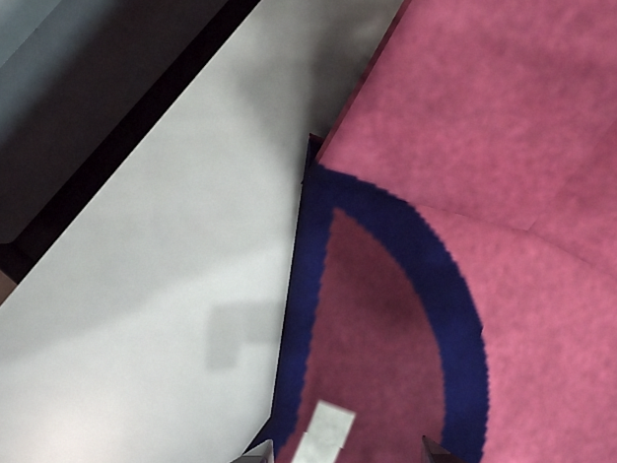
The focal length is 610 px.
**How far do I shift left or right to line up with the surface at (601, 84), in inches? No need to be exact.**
Right 2 in.

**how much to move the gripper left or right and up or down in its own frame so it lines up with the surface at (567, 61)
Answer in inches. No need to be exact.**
Right 2 in, then up 3 in.

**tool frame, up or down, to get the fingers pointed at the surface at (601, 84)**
Up.

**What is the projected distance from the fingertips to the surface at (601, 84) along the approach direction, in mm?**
~31 mm.

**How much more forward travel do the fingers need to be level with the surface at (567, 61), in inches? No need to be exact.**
~1 in.

